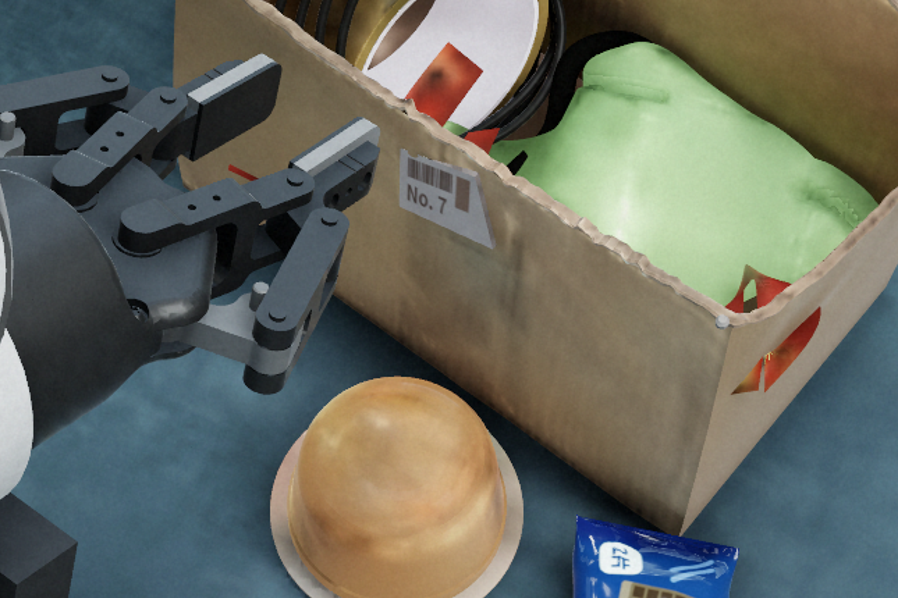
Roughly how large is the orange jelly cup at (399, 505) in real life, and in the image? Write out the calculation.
Actual size ≈ 8.6 cm
Opposite edges: (309, 596), (482, 423)
Size in the image = √((482 - 309)² + (596 - 423)²) = 245 px
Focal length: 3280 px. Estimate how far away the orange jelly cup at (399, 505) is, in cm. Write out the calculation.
Distance = focal length × actual size / size in the image = 3280 × 8.6 / 245 = 115.1 cm
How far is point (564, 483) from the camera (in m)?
1.138
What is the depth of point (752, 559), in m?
1.124
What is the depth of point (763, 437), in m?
1.146
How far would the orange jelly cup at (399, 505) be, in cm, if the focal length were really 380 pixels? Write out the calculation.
Distance = focal length × actual size / size in the image = 380 × 8.6 / 245 = 13.3 cm
